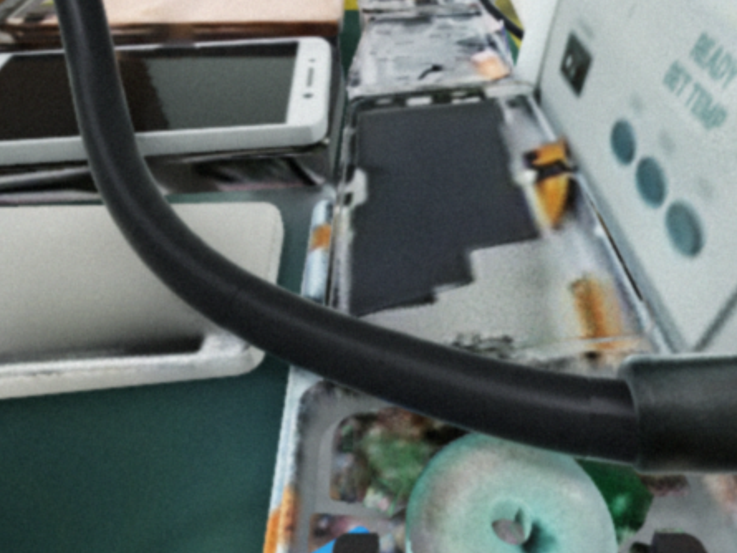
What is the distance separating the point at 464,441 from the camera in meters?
0.12

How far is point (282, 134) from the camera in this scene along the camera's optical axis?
20.0 cm

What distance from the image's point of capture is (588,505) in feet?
0.34

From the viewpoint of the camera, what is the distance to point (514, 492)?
0.354 ft

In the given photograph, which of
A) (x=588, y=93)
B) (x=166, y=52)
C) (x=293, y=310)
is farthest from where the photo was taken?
(x=166, y=52)

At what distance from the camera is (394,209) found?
171mm

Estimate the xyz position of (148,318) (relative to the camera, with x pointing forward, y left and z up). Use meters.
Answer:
(0.156, 0.062, -0.012)

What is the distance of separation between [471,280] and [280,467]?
70 mm

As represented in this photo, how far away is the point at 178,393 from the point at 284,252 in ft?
0.19

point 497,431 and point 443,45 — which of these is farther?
point 443,45

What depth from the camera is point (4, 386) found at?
149 mm

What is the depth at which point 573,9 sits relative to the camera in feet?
0.58

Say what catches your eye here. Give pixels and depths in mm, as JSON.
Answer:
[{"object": "white framed phone", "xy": [262, 106], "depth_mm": 209}]

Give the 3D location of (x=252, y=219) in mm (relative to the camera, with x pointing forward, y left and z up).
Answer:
(184, 39, 20)

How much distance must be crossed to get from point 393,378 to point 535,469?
37 mm

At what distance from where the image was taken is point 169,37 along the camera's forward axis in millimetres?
254

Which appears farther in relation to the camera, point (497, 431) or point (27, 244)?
point (27, 244)
